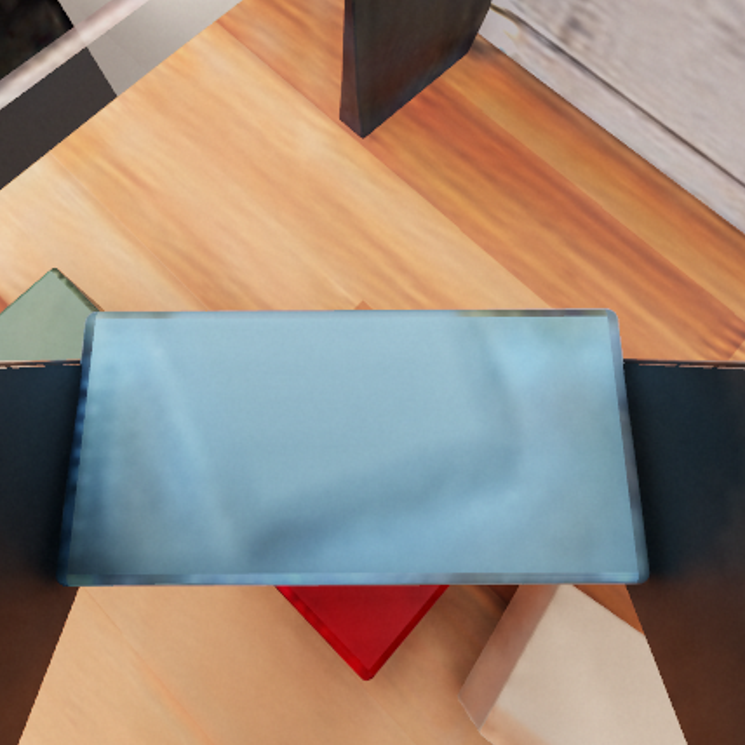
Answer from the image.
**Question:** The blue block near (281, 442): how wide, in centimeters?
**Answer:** 2.8 centimeters or so.

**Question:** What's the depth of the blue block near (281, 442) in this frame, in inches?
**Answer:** Somewhere near 3.0 inches.

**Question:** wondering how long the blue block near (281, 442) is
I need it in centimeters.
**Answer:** It measures roughly 5.9 centimeters.

